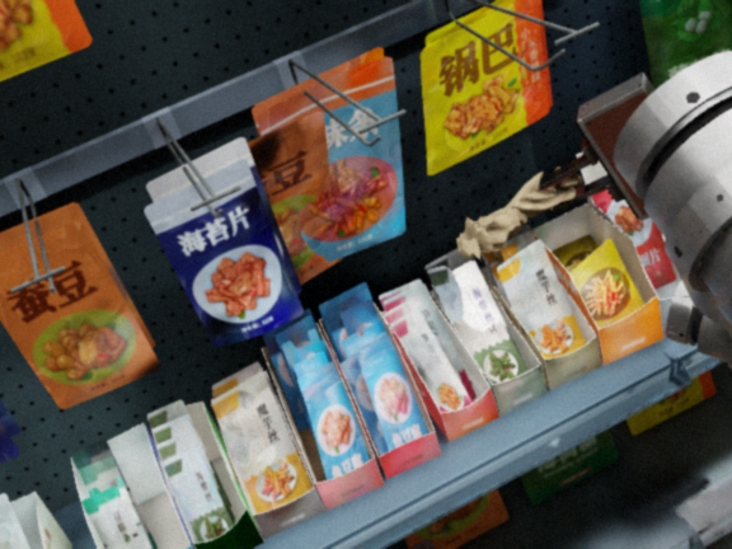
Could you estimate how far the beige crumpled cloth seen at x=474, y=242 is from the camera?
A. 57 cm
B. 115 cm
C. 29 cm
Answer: B
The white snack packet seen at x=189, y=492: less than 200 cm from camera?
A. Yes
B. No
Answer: A
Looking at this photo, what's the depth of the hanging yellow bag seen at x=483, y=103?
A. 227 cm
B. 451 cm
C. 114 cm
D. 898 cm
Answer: C
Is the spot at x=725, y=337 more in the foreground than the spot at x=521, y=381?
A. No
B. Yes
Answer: B
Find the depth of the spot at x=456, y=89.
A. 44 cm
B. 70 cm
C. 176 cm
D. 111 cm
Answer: D
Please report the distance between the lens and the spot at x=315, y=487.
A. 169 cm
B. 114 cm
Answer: B
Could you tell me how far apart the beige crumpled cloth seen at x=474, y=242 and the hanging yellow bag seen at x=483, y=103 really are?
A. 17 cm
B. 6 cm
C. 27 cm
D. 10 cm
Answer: A
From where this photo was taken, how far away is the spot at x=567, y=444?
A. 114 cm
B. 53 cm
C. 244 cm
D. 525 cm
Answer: A
